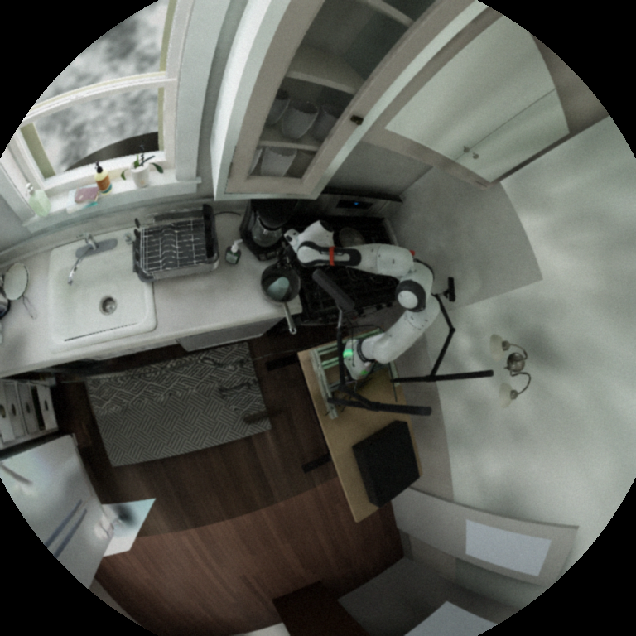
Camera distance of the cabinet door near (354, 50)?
Maybe 280 mm.
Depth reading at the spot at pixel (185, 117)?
The spot at pixel (185, 117) sits about 548 mm away.
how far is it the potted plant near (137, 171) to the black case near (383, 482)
They're about 1944 mm apart.
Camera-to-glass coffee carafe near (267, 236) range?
Its depth is about 1088 mm.
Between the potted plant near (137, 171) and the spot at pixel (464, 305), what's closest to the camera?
The potted plant near (137, 171) is the nearer one.
